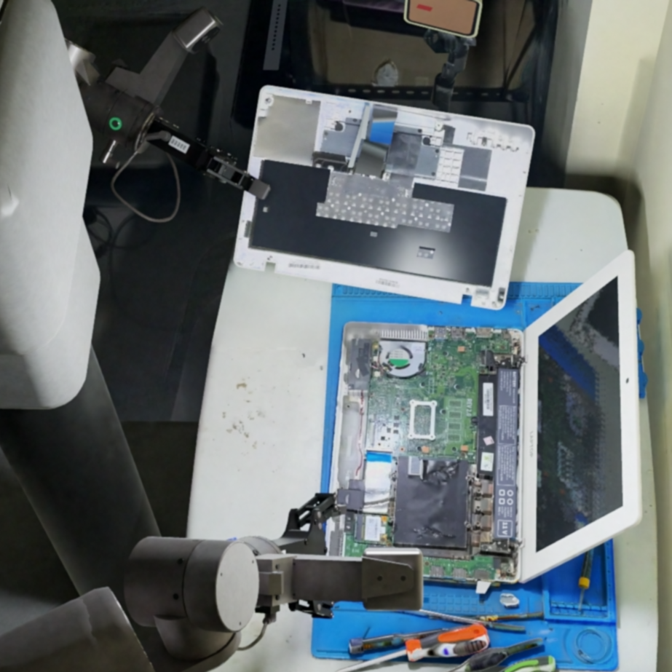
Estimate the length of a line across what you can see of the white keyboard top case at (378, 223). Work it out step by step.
Actual size ≈ 20.0 cm
Opposite edges: (368, 288), (398, 105)
Size in the image = sqrt((398 - 368)^2 + (288 - 105)^2) = 185 px
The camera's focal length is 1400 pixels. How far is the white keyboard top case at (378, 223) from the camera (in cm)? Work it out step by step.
Depth = focal length * actual size / size in the image = 1400 * 20.0 / 185 = 151.4 cm
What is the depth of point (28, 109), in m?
1.056
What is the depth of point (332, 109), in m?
1.519
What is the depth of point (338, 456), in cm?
149.5
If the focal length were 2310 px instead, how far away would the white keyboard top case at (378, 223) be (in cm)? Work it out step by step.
Depth = focal length * actual size / size in the image = 2310 * 20.0 / 185 = 249.7 cm
